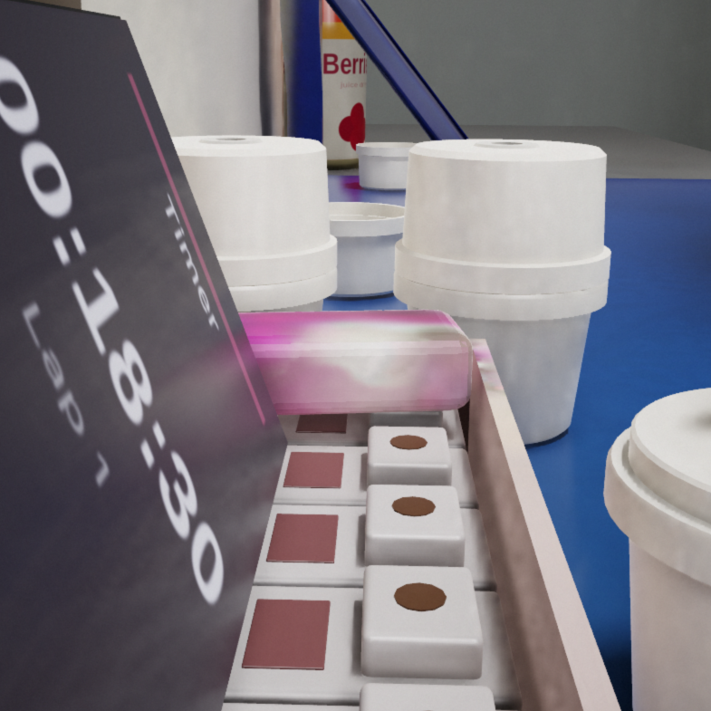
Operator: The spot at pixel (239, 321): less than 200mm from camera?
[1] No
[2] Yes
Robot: 2
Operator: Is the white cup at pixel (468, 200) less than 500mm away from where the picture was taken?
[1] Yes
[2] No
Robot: 1
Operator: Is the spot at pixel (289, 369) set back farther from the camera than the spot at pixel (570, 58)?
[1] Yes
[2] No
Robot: 2
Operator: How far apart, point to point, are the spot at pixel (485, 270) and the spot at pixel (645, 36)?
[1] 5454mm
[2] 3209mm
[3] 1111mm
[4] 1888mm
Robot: 4
